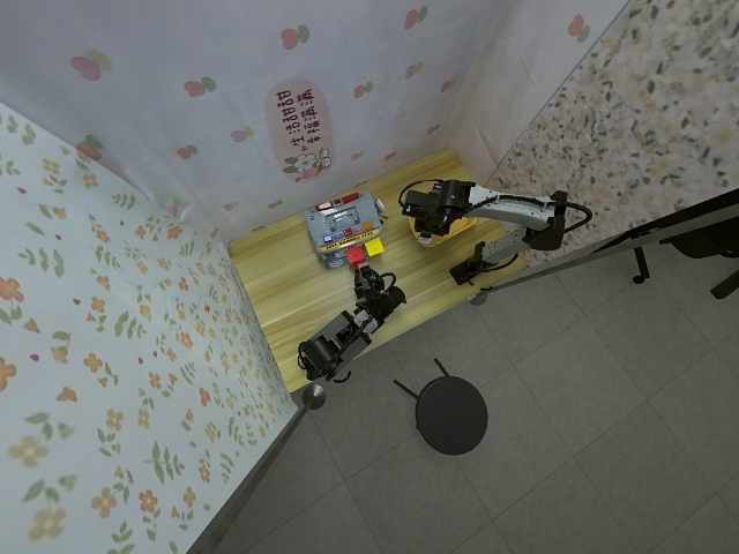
How far away from the viewer does the toy garage @ [348, 242] sit in mm? Just the number.
889

the depth at the surface at [360, 253] in mm? Just the number.
909

Tell me the distance from the viewpoint to the surface at [304, 396]. Report lengths in mm. Just the number.
1582

What depth does the camera see the surface at [455, 401] at in mm? Just the number.
1187

How far does the surface at [316, 354] lie from the point of view of this shot in mm? Just the number.
546

Depth estimate for the surface at [412, 240], please. Report lengths in mm. Just the number.
1034

need distance the surface at [455, 401] to the toy garage @ [348, 242]
Report lengths in mm. Just the number.
850

Pick the farther one: the surface at [236, 259] or the surface at [673, 241].
surface at [673, 241]

